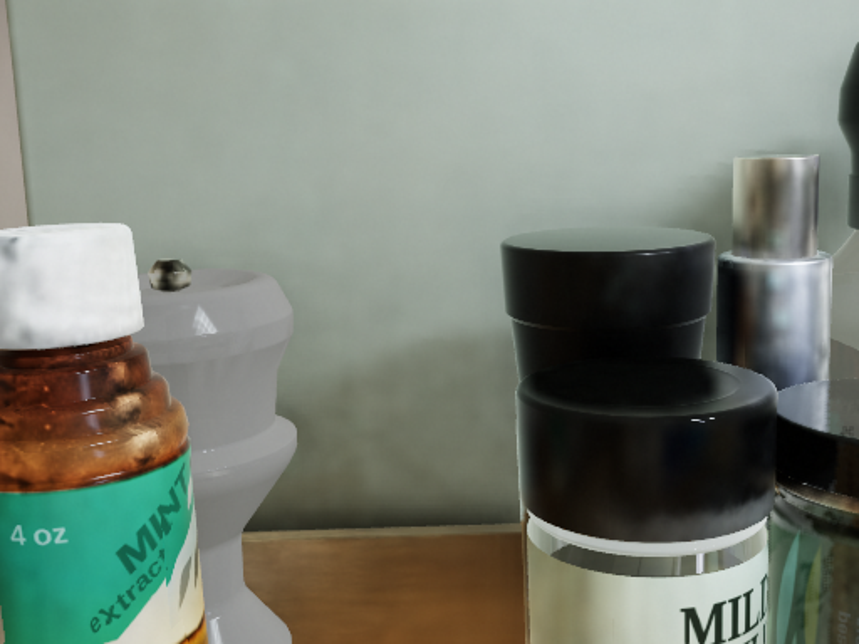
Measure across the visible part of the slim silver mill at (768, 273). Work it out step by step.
Physical size ≈ 2.5 cm
Edges: (716, 273), (831, 273)
Size in the image = 831 - 716 = 115 px
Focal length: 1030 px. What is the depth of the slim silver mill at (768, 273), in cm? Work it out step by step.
Distance = focal length · physical size / size in the image = 1030 · 2.5 / 115 = 22.4 cm
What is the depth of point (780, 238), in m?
0.228
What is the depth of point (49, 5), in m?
0.295
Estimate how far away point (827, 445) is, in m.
0.184
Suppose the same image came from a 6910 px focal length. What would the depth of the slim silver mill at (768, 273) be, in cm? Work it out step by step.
Distance = focal length · physical size / size in the image = 6910 · 2.5 / 115 = 150.2 cm
